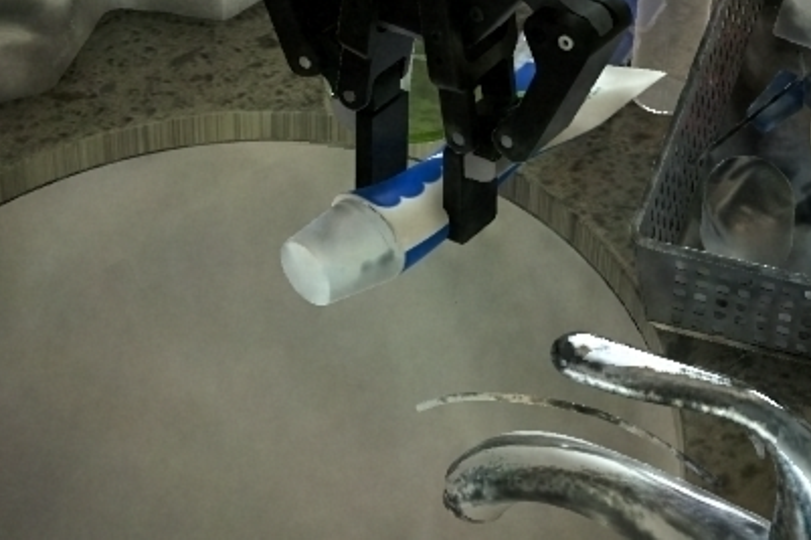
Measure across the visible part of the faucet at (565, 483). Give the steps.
True span ≈ 9.2 cm
Edge pixels: (446, 471), (725, 500)
Span in pixels = √((725 - 446)² + (500 - 471)²) = 281 px
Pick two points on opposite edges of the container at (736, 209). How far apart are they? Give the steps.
True span ≈ 3.6 cm
Edge pixels: (702, 206), (794, 214)
Span in pixels = √((794 - 702)² + (214 - 206)²) = 92 px
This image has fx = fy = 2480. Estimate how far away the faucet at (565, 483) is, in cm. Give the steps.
Depth = focal length · true span / span in pixels = 2480 · 9.2 / 281 = 81.2 cm
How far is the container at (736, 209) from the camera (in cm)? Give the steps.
Depth = focal length · true span / span in pixels = 2480 · 3.6 / 92 = 97.0 cm
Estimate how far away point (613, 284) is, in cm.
98.9
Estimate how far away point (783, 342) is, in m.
0.948
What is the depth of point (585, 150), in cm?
102.9
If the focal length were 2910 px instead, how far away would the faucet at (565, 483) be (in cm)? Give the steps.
Depth = focal length · true span / span in pixels = 2910 · 9.2 / 281 = 95.3 cm
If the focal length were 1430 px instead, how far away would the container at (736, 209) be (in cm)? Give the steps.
Depth = focal length · true span / span in pixels = 1430 · 3.6 / 92 = 56.0 cm
